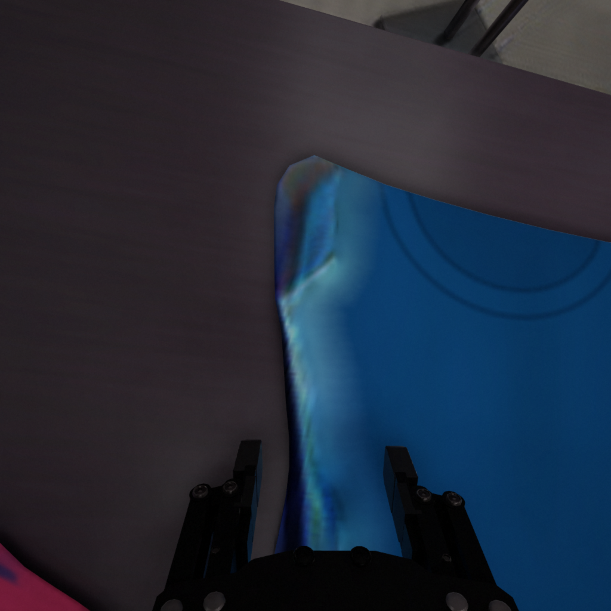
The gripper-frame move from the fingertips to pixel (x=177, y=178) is 69mm left, 106mm up and 73mm forward.
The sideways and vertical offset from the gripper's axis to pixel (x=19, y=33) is 141mm left and 170mm up.
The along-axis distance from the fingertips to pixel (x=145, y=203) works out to 64mm.
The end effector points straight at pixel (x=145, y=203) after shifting 83mm left and 95mm up.
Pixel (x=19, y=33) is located 238mm from the end effector's fingertips.
